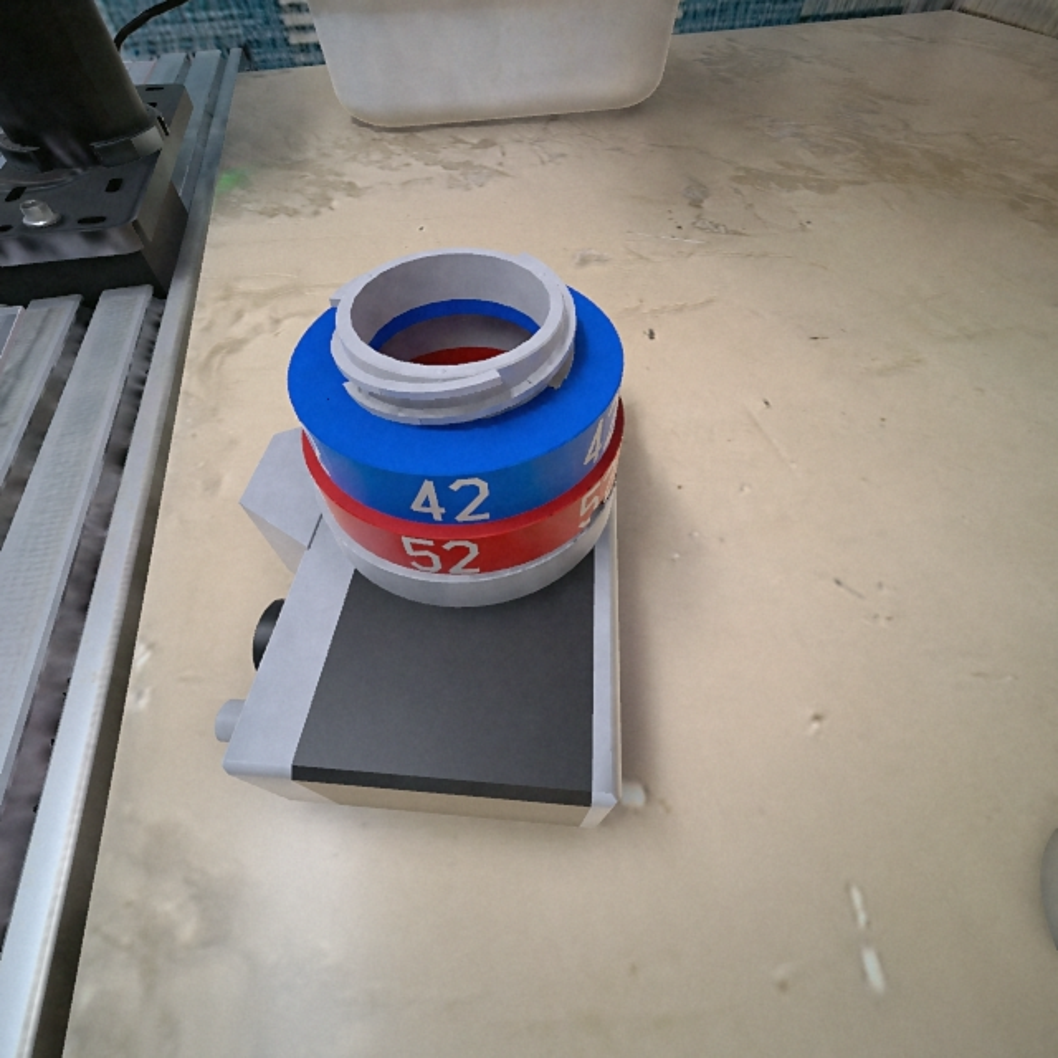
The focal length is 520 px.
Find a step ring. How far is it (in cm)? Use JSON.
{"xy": [503, 465], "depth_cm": 7.8}
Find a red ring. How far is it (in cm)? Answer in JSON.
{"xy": [442, 557], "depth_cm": 9.1}
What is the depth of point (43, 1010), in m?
0.097
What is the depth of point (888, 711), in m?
0.122
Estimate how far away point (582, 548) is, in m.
0.106
